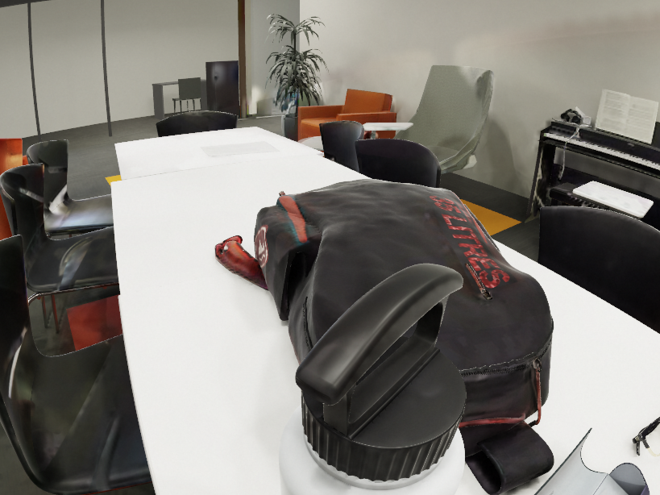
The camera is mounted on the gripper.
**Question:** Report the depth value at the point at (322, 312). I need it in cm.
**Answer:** 37.4 cm

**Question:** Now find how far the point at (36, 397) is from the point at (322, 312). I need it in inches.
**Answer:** 29.0 in

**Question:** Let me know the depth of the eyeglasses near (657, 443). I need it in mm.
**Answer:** 348 mm

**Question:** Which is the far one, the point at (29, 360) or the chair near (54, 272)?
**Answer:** The chair near (54, 272)

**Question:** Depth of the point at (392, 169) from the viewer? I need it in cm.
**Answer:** 157.2 cm

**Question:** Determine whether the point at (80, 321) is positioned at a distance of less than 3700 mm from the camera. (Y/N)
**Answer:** Y

